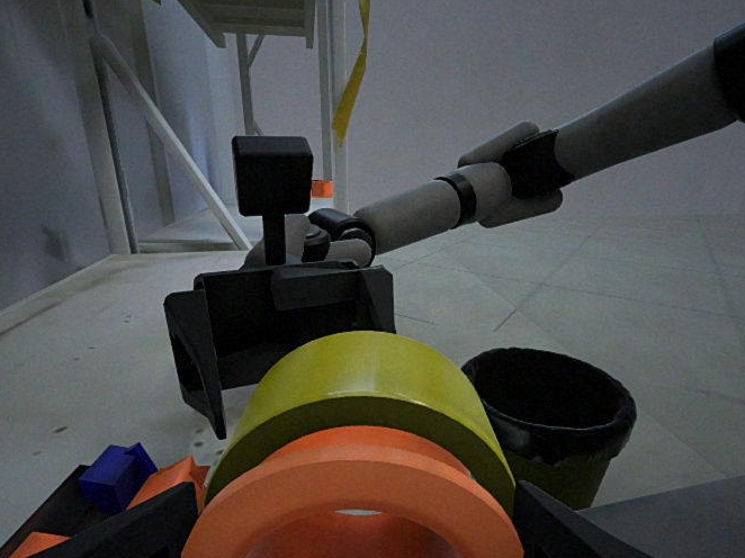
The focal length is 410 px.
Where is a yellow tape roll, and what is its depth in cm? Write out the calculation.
Location: (313, 388)
Opposite edges: (239, 418), (491, 428)
Size in pixels = √((491 - 239)² + (428 - 418)²) = 252 px
Actual size ≈ 7.5 cm
Distance from the camera = focal length · actual size / size in pixels = 410 · 7.5 / 252 = 12.2 cm
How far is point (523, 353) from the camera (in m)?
0.845
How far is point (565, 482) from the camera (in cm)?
63.9
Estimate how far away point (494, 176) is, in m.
0.485
